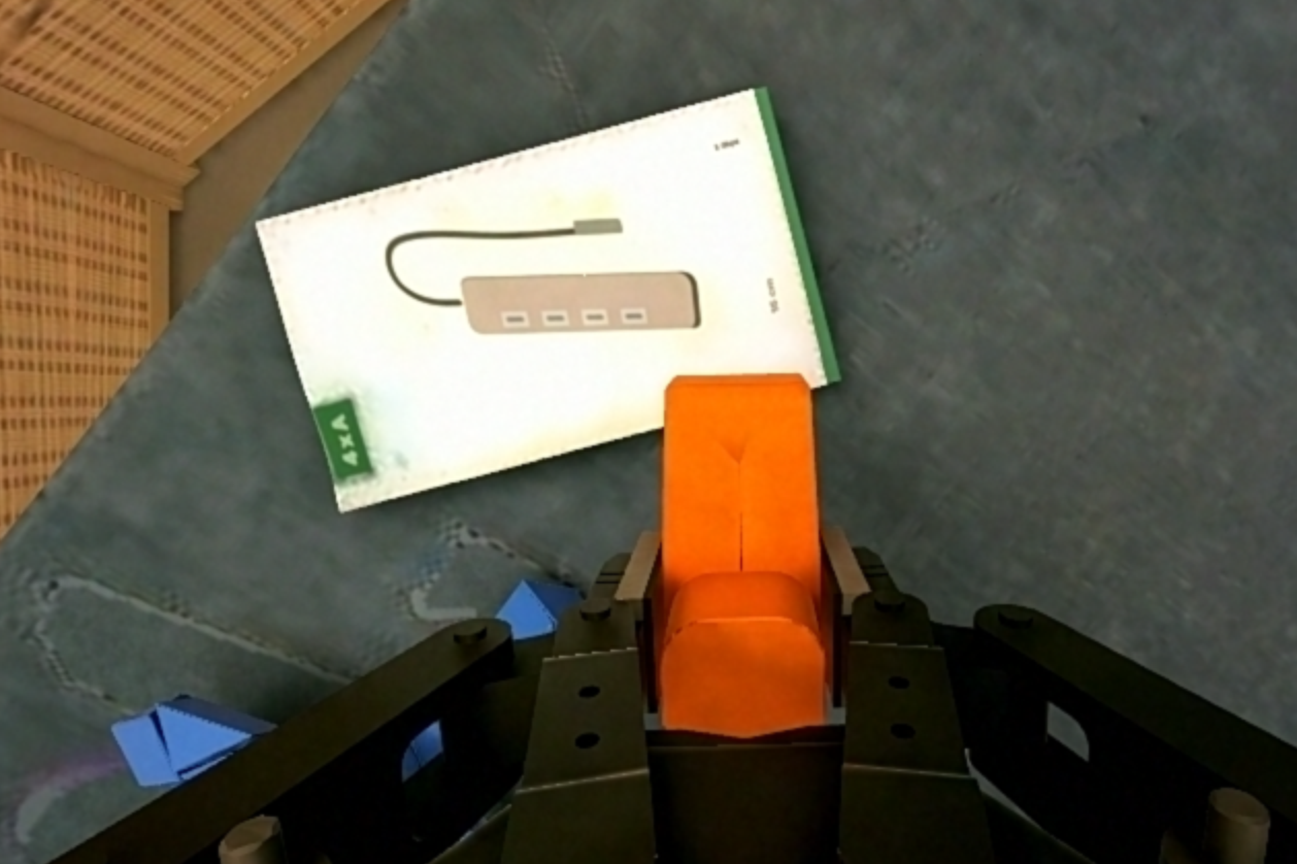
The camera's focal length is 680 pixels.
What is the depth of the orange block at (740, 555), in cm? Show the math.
True size ≈ 3.1 cm
Edge pixels: (662, 555), (820, 555)
Size in the image = 820 - 662 = 158 px
Distance = focal length × true size / size in the image = 680 × 3.1 / 158 = 13.3 cm
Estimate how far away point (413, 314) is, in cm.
25.3
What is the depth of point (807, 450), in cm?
13.9
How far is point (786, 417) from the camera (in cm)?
14.1
